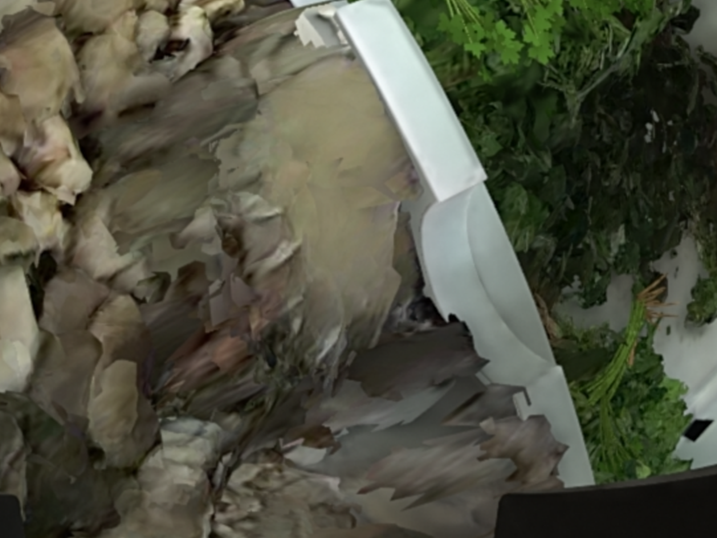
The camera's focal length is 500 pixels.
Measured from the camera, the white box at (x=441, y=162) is 206 millimetres away.
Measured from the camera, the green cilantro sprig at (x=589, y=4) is 338 millimetres away.
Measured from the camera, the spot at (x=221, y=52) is 229 millimetres away.
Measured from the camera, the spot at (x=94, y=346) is 196 millimetres away.
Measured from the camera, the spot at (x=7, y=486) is 158 millimetres away.
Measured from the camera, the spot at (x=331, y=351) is 231 millimetres away.
